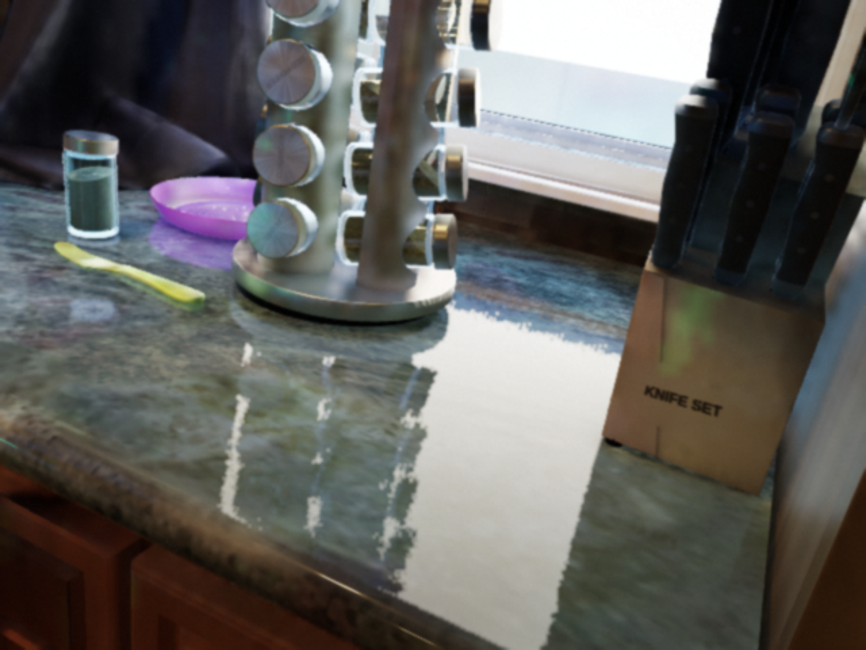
<question>how big is the pepper container seen at (x=88, y=214) lengthwise</question>
<answer>About 74 mm</answer>
